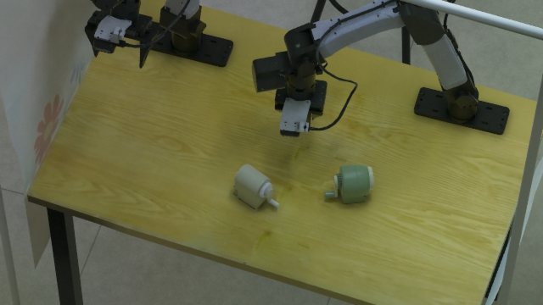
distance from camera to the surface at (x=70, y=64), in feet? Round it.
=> 15
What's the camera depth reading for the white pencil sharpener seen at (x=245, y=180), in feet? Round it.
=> 15
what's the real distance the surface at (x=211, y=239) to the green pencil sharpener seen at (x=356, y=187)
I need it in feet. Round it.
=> 1
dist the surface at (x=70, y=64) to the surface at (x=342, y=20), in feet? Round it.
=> 2
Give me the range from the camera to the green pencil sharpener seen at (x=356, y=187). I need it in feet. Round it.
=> 15
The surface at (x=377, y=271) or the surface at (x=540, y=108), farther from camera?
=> surface at (x=377, y=271)
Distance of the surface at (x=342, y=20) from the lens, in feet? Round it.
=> 14
